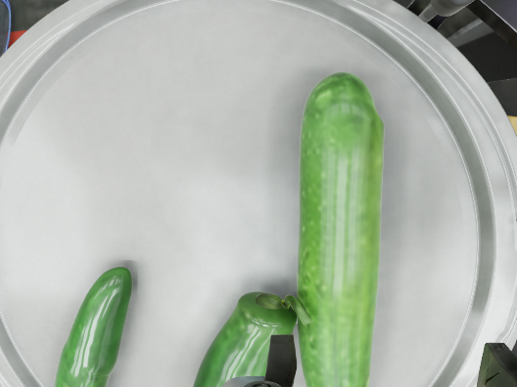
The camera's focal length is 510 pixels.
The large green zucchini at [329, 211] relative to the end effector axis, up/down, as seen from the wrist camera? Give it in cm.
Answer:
up 4.0 centimetres
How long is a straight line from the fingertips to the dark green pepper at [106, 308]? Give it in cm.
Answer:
15.6 centimetres
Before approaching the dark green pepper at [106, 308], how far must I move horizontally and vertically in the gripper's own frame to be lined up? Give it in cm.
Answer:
left 13.3 centimetres and down 1.3 centimetres
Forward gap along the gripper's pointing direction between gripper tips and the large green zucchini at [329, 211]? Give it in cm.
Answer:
6.6 centimetres
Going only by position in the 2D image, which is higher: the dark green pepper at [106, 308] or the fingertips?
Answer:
the dark green pepper at [106, 308]
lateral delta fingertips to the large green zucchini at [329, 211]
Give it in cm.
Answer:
left 1.7 centimetres
